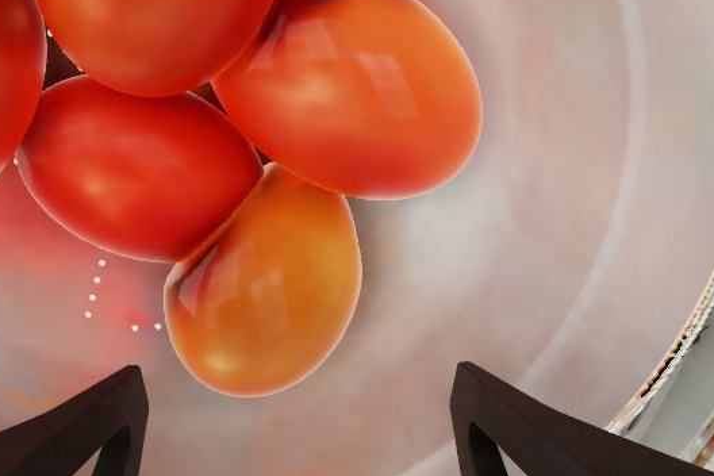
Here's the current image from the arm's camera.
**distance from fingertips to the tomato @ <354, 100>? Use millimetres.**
Around 66 mm

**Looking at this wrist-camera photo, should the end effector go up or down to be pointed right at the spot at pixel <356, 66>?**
Up

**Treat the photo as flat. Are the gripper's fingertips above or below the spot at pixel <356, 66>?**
Below

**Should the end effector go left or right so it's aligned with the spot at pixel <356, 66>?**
Right

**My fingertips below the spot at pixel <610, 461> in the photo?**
No

